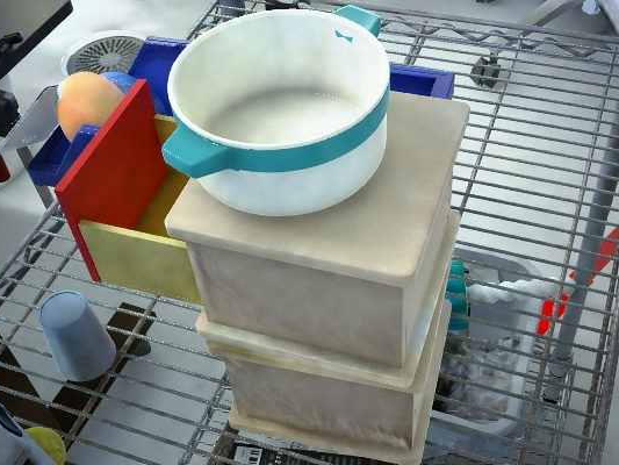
more distant: the white pot near (279,137) or the small cup near (79,338)	The small cup
more distant: pixel (123,305) or the wooden box near (323,410)	Pixel (123,305)
more distant: pixel (14,293) or pixel (555,392)	Pixel (14,293)
pixel (139,119) depth (from camera)	584 millimetres
straight-line distance the white pot near (279,137) to pixel (139,119)	127 millimetres
pixel (409,137) depth value	505 millimetres
camera range to pixel (254,334)	538 millimetres
direct distance the small cup near (79,338)–the wooden box near (323,410)	200 millimetres
